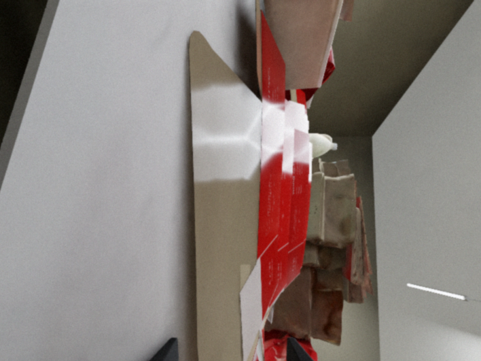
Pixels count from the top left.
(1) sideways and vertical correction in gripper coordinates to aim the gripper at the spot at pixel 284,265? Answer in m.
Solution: right by 0.09 / down by 0.08
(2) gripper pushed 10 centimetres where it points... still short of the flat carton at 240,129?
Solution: no
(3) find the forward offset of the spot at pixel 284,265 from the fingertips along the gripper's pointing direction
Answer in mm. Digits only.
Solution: 217
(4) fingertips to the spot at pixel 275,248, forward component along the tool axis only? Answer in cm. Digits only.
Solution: 17
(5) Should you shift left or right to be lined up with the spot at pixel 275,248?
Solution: right
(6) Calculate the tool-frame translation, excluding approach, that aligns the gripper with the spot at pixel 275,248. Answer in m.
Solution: right by 0.06 / down by 0.03
